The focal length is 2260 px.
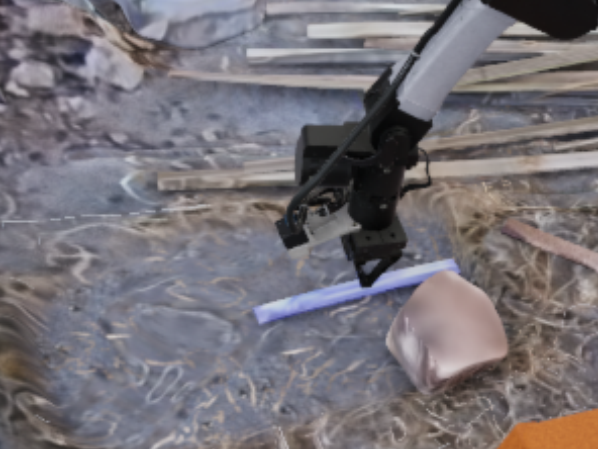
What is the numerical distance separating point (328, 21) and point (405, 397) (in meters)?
0.692

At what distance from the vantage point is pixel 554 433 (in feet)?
7.711

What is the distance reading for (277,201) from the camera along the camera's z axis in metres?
2.900

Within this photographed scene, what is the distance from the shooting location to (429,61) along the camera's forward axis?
8.193 feet

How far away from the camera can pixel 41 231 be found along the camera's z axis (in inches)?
112.80

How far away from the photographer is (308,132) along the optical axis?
8.490 ft

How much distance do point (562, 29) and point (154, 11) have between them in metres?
0.805

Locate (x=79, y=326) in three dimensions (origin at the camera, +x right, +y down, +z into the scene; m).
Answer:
(-0.265, 0.124, 2.744)

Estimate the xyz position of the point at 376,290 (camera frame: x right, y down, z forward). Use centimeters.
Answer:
(9.6, 8.1, 277.6)

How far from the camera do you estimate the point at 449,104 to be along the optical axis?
301.9 centimetres

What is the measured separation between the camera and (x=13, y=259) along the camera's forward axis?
282.9 centimetres

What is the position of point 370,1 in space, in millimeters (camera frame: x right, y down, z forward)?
(101, -314, 3171)

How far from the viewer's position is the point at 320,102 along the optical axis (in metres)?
3.045

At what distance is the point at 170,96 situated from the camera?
3062mm

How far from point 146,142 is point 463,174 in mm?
426
